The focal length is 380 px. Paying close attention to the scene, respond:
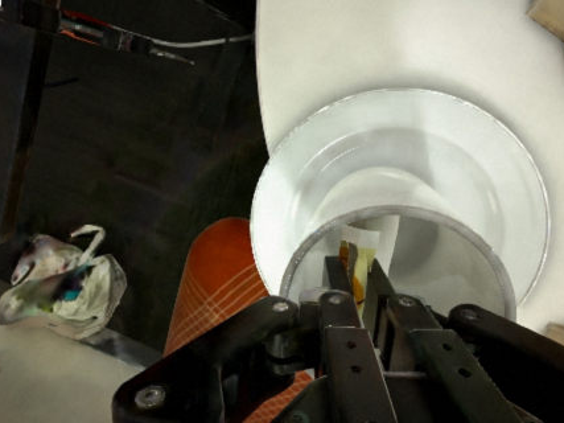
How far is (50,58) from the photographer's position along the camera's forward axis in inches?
42.26

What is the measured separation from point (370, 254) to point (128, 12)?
1.089 meters

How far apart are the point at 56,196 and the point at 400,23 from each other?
1.233 metres

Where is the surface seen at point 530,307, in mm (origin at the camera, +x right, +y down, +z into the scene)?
(173, 67, 260)

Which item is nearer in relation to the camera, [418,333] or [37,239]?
[418,333]

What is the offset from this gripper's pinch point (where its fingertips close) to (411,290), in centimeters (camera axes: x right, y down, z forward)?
(5.1, 2.0, 6.6)

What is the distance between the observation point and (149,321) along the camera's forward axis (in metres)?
1.258

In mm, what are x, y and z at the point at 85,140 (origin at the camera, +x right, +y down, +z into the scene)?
(-569, -204, 1122)

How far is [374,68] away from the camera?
23.8 centimetres

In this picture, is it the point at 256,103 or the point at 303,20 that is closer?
the point at 303,20

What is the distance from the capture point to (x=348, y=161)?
10.08 inches

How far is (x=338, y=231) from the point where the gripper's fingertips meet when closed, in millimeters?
95

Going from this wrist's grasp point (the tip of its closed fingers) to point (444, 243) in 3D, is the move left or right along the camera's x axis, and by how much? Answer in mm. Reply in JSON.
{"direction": "right", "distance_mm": 68}

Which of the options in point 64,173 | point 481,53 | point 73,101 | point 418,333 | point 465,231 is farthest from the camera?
point 64,173

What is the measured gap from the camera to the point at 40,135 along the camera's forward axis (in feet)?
3.759

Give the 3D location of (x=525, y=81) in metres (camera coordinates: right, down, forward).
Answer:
(0.145, -0.078, 0.223)

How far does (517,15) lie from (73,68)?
1.144m

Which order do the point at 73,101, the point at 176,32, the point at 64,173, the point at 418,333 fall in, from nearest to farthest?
the point at 418,333 → the point at 176,32 → the point at 73,101 → the point at 64,173

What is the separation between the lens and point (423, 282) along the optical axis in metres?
0.234

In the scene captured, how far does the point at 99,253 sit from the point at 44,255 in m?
0.149

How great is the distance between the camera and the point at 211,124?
950mm

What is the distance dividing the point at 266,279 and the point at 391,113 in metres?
0.144

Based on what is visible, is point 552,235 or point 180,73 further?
point 180,73

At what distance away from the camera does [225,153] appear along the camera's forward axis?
3.451 feet

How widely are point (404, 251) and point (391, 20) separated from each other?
147mm

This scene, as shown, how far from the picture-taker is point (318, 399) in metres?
0.085

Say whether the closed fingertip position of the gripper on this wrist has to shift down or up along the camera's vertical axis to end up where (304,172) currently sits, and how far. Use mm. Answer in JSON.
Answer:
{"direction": "up", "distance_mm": 56}
